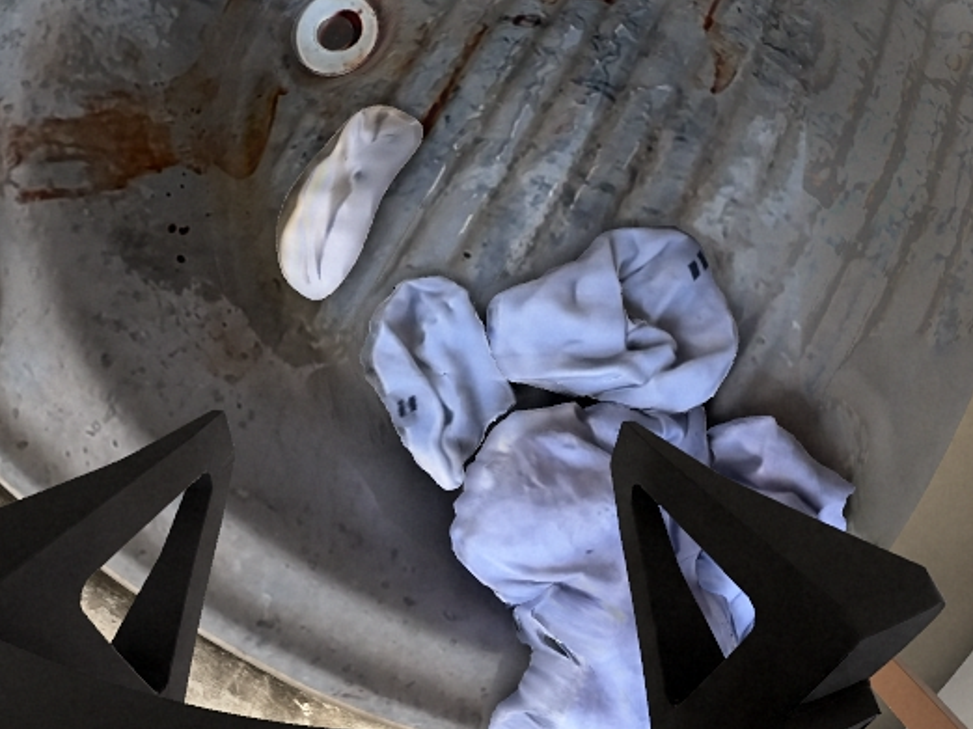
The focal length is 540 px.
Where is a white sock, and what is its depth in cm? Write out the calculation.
Location: (319, 209)
Opposite edges: (290, 283), (388, 106)
Apparent span = √((388 − 290)² + (283 − 106)²) = 202 px
Physical span ≈ 11.7 cm
Distance from the camera = focal length × physical span / apparent span = 540 × 11.7 / 202 = 31.3 cm
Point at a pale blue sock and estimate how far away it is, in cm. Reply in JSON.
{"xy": [636, 284], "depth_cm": 26.9}
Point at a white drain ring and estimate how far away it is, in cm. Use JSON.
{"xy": [321, 6], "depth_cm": 34.5}
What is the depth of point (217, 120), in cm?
33.4
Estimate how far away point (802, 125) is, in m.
0.253
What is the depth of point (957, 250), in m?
0.199
